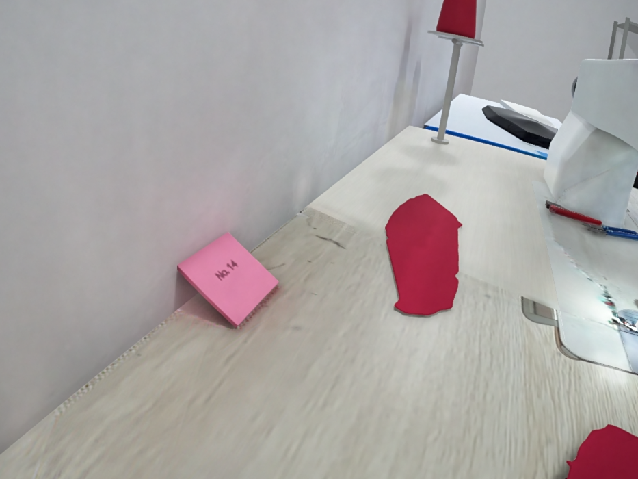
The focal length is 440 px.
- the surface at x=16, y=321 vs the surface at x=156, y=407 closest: surface at x=16, y=321
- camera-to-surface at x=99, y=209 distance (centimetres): 18.5
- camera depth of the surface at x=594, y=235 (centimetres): 48.3
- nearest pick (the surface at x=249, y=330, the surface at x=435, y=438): surface at x=435, y=438
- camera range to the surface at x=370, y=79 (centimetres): 54.1
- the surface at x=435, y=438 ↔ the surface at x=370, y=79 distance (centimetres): 45.9
